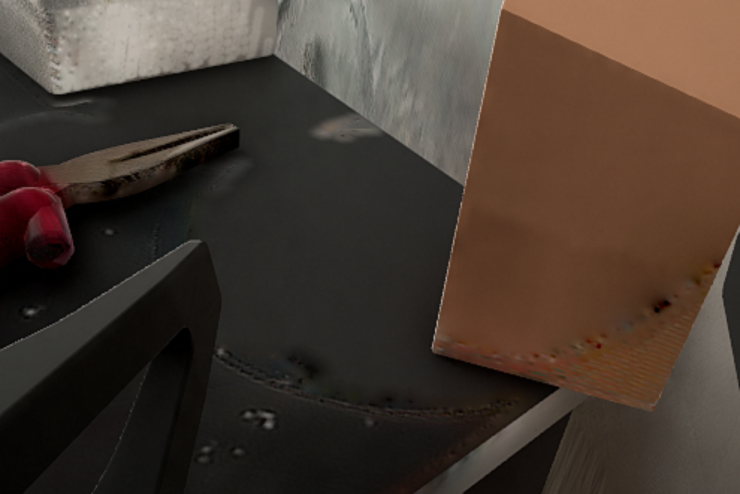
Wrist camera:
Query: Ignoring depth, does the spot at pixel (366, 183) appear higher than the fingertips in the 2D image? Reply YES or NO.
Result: YES
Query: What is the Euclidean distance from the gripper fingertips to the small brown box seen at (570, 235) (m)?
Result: around 0.074 meters
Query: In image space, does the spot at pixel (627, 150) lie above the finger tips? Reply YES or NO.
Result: YES
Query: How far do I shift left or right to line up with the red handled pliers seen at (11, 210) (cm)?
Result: left by 13.3 centimeters
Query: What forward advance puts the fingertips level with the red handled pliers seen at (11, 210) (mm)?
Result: around 82 millimeters
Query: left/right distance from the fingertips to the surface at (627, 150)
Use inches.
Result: right by 1.5 inches
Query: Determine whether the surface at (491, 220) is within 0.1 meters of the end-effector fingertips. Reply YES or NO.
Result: YES
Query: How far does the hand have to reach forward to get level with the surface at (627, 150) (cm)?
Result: around 5.6 centimeters
